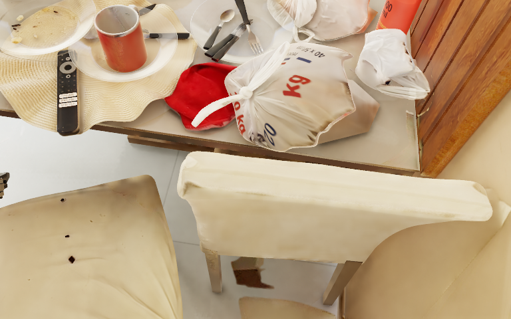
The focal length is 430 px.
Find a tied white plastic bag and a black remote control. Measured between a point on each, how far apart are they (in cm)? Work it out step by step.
Tied white plastic bag: pixel (316, 102), depth ~ 69.2 cm
Black remote control: pixel (68, 92), depth ~ 82.4 cm
Offset in the image plane ~ 45.9 cm
Depth offset = 82.4 - 69.2 = 13.2 cm
Total distance = sqrt(offset in the image plane**2 + depth offset**2) = sqrt(45.9**2 + 13.2**2) = 47.8 cm
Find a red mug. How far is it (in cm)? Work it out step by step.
Location: (119, 18)
Edges: (114, 5), (127, 72)
Span in the image = sqrt((127 - 114)**2 + (72 - 5)**2) = 68 px
True span ~ 12.9 cm
Distance = focal length * true span / span in the image = 430 * 12.9 / 68 = 81.6 cm
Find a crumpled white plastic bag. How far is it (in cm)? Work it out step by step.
Location: (390, 58)
Edges: (370, 32), (401, 98)
Span in the image = sqrt((401 - 370)**2 + (98 - 32)**2) = 73 px
True span ~ 14.1 cm
Distance = focal length * true span / span in the image = 430 * 14.1 / 73 = 83.1 cm
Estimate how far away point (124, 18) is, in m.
0.857
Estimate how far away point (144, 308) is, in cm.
94.8
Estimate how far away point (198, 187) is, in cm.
54.5
